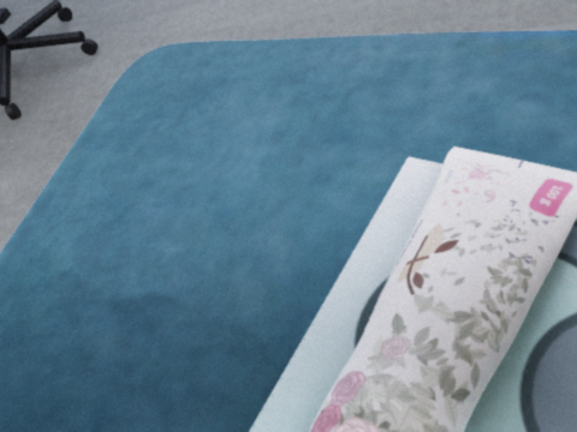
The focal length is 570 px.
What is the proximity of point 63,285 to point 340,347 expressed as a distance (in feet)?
0.837

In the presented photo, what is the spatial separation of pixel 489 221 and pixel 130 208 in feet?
0.951

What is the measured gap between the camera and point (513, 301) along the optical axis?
0.544 feet

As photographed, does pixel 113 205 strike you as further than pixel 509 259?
Yes

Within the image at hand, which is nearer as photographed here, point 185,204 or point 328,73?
point 185,204

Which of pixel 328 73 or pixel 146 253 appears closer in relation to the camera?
pixel 146 253

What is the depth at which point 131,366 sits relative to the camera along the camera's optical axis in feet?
1.079

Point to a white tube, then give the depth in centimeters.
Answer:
(442, 335), 15.8 centimeters

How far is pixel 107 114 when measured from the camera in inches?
19.51

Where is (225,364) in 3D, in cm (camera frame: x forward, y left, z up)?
(31.0, 3.4, -8.0)

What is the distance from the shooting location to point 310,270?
1.081 feet

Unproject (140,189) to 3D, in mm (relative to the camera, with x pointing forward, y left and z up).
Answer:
(422, 109, 20)

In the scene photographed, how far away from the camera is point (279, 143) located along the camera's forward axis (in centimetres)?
40.4

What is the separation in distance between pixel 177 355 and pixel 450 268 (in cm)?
19.8

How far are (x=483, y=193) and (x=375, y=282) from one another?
49mm

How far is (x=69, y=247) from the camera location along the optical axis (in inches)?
16.03

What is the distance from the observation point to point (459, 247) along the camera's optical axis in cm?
17.7

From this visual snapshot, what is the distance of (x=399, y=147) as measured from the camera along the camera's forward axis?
1.201ft
